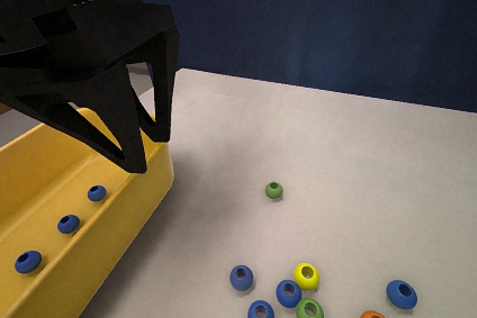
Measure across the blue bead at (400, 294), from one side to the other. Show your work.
True size ≈ 1.8 cm
Edge pixels: (392, 303), (410, 285)
Size in the image = sqrt((410 - 392)^2 + (303 - 285)^2) = 25 px
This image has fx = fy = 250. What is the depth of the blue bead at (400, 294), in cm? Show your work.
Distance from the camera = focal length * true size / size in the image = 250 * 1.8 / 25 = 18.0 cm
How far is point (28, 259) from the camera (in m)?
0.211
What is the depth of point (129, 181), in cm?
19.9
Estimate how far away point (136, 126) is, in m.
0.132
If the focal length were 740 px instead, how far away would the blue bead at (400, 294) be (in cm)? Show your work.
Distance from the camera = focal length * true size / size in the image = 740 * 1.8 / 25 = 53.3 cm
